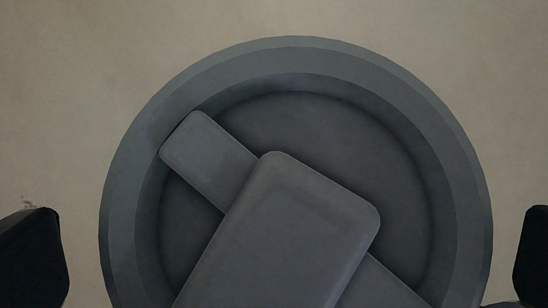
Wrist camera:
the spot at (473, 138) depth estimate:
0.235m
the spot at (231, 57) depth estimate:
0.095m
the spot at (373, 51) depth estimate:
0.237m
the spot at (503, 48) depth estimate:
0.237m
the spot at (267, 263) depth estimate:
0.088m
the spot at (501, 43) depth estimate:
0.237m
